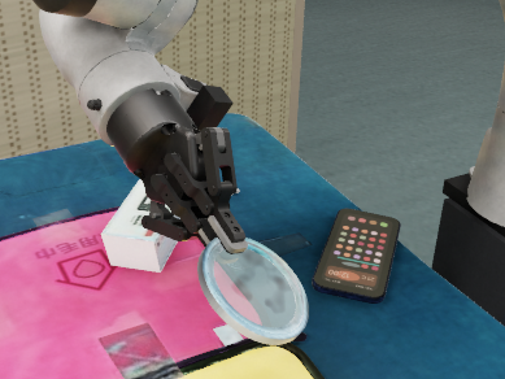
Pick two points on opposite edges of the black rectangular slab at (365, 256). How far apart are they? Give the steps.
Real size ≈ 8.4 cm
Edge pixels: (323, 247), (393, 263)
Apparent size = √((393 − 323)² + (263 − 247)²) = 72 px
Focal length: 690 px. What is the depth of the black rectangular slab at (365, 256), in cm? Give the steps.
Depth = focal length × real size / apparent size = 690 × 8.4 / 72 = 80.5 cm
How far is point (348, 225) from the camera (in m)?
0.884
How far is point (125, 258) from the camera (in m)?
0.793
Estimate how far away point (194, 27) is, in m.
1.741
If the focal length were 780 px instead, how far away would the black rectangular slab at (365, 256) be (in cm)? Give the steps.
Depth = focal length × real size / apparent size = 780 × 8.4 / 72 = 91.0 cm
